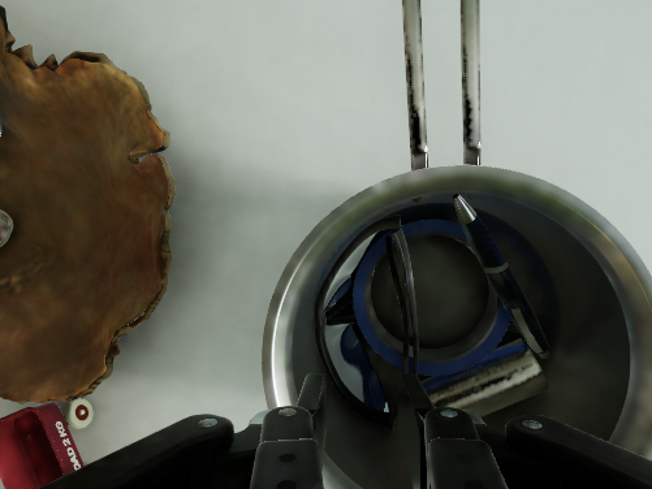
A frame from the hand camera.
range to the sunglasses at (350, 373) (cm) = 26.7
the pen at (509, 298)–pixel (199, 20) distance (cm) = 28.0
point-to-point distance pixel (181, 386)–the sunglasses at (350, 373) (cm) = 13.7
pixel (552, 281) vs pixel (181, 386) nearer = pixel (552, 281)
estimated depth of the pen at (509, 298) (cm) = 22.1
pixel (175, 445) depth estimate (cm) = 9.0
